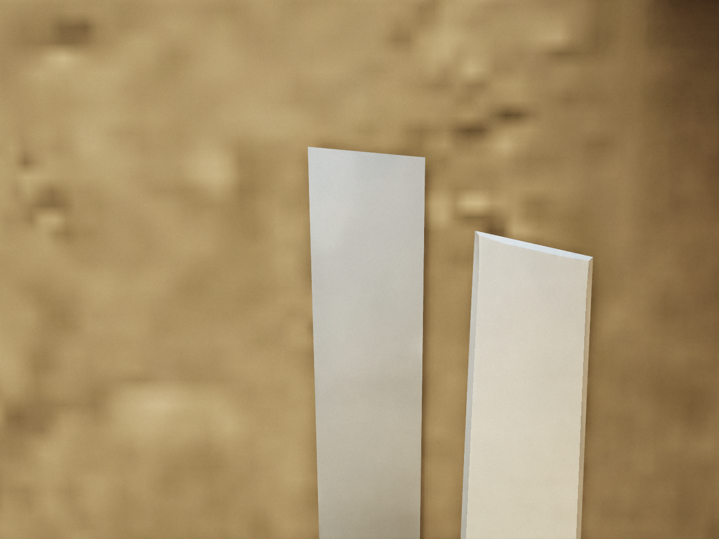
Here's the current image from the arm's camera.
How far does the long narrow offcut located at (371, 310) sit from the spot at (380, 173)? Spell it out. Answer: Thirty millimetres.
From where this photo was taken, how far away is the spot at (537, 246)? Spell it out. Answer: One hundred sixty-nine millimetres.
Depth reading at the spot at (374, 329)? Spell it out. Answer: One hundred seventy-three millimetres.
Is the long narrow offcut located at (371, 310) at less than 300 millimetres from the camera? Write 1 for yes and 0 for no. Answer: 1
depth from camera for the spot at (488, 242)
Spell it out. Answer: One hundred sixty-eight millimetres.
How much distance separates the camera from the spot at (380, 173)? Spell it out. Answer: One hundred sixty-five millimetres.
